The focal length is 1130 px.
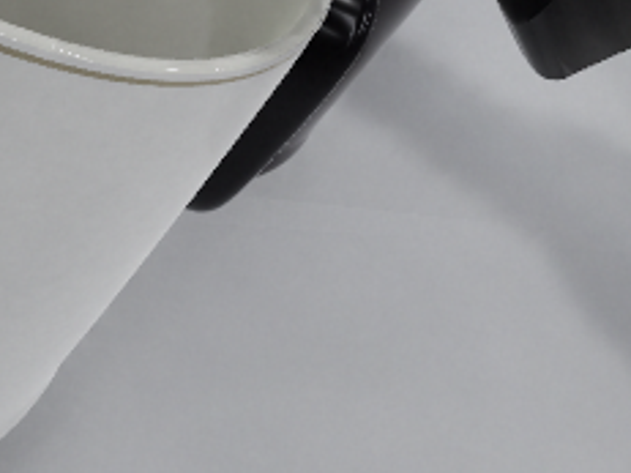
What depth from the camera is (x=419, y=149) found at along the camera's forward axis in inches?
11.76

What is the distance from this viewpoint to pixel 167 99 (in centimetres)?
10.9

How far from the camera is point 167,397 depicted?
203 millimetres

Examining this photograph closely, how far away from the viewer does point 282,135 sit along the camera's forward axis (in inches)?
6.87

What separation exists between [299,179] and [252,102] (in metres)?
0.14

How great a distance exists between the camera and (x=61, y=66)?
100 millimetres

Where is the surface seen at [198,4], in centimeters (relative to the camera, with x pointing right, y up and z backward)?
(-1.7, 3.3, -16.4)

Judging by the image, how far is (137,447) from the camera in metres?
0.19

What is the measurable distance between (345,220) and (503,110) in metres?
0.10

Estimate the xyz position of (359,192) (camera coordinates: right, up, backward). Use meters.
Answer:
(0.011, 0.011, -0.271)

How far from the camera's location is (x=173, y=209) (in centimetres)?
13.5

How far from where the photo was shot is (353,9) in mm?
164

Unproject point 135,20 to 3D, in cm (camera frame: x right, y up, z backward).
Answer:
(-2.7, 3.3, -17.5)

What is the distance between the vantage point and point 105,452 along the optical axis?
19.0cm
